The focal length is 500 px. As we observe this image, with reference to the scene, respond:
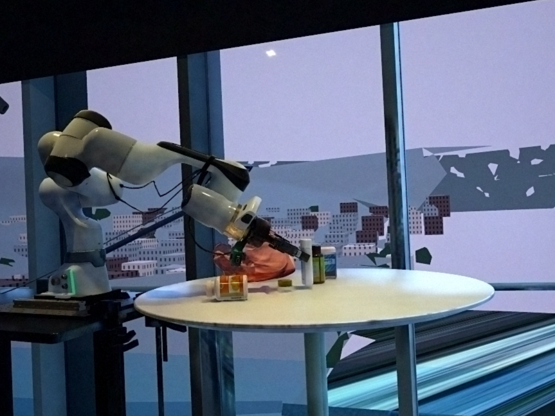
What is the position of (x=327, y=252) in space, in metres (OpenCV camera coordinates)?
(0.147, 0.132, 1.485)

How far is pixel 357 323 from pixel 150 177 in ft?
2.261

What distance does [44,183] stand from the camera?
5.290 ft

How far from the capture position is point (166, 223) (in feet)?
7.049

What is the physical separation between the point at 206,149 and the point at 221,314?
5.635ft

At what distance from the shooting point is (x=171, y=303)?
3.841 feet

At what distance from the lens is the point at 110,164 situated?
127.6cm

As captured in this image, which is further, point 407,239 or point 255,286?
point 407,239

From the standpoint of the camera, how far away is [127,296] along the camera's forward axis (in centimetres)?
172.0

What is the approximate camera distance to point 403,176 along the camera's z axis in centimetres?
224.0

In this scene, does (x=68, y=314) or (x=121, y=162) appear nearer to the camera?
(x=121, y=162)

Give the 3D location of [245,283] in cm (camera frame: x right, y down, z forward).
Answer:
(-7.3, 17.5, 117.3)

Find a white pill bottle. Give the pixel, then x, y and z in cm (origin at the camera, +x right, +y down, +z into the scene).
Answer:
(226,287), at (-11.8, 18.3, 116.8)

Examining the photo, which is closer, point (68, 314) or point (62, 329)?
point (62, 329)

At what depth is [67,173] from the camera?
51.04 inches

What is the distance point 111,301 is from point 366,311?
2.612 ft

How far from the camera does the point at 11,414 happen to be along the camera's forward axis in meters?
1.863

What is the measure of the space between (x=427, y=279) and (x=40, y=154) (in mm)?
1118
